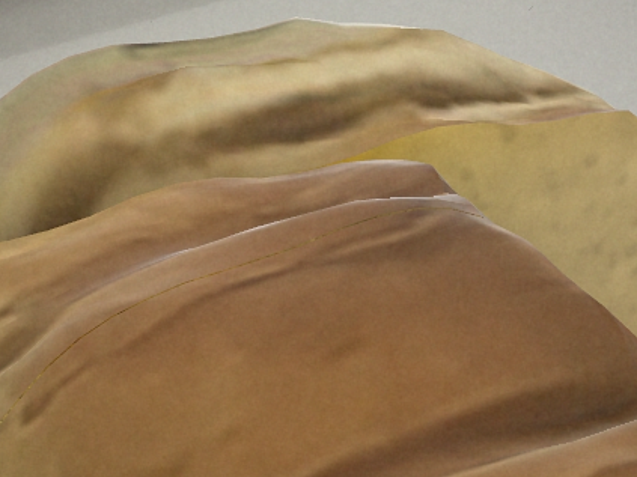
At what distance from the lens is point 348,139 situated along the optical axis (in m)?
0.51

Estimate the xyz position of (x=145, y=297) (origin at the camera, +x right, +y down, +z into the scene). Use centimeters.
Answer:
(-2.2, 0.8, 45.0)

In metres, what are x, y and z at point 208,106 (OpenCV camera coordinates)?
(-0.016, -0.019, 0.506)

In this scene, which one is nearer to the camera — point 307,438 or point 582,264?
point 307,438

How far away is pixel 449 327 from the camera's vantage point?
0.44 metres

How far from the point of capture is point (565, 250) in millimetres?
534

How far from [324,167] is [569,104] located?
0.05m

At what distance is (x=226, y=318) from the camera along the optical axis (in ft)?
1.45

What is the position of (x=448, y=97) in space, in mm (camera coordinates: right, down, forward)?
(19, -21, 521)

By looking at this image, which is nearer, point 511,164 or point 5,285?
point 5,285

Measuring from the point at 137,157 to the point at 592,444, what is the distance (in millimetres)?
105

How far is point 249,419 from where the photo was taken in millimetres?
428

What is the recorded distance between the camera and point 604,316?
0.45 metres

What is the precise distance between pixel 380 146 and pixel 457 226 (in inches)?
2.04

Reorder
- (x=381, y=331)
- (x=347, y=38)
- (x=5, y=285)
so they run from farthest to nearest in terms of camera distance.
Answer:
(x=347, y=38)
(x=5, y=285)
(x=381, y=331)

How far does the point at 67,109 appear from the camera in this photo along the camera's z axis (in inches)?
19.76

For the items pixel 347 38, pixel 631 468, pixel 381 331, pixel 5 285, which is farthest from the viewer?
pixel 347 38

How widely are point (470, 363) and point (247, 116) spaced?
82mm

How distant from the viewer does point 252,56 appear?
20.24 inches

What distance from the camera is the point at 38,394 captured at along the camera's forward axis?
44.3 centimetres

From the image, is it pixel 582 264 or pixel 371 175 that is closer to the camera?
pixel 371 175

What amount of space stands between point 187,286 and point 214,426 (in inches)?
1.08
